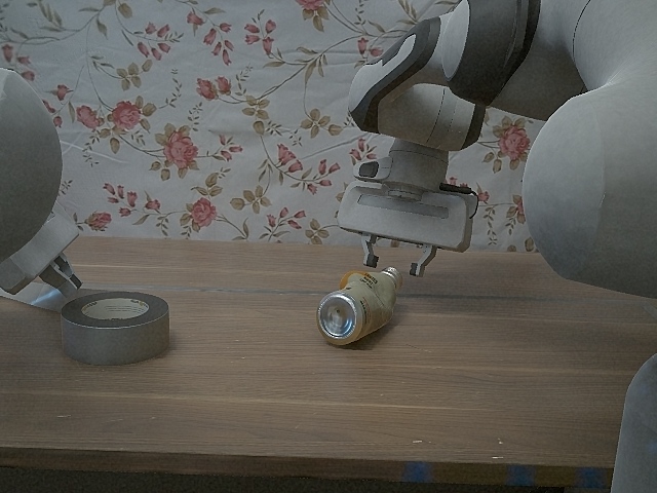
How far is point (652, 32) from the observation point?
0.473m

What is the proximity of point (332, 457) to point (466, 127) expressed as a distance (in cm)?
48.5

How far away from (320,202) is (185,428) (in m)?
0.724

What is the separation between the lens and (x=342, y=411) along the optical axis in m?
0.886

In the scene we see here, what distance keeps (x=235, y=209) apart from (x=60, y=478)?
3.956 ft

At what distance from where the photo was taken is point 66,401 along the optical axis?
882 mm

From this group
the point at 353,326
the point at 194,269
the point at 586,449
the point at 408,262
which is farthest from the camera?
the point at 408,262

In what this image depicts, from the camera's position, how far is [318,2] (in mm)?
1401

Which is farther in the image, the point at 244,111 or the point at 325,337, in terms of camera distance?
the point at 244,111

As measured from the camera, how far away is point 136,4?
1383 millimetres

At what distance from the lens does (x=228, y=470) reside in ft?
2.620

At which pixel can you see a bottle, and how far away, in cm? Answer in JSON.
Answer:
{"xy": [356, 309], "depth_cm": 102.8}

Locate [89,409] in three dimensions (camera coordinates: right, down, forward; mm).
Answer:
(-253, 173, 867)

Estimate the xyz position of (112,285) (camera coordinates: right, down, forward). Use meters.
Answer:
(-0.329, 0.059, 1.243)

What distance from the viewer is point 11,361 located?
973mm

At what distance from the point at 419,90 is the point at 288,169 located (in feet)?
1.526

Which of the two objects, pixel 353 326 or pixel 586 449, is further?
pixel 353 326

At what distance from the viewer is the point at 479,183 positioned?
4.925 ft
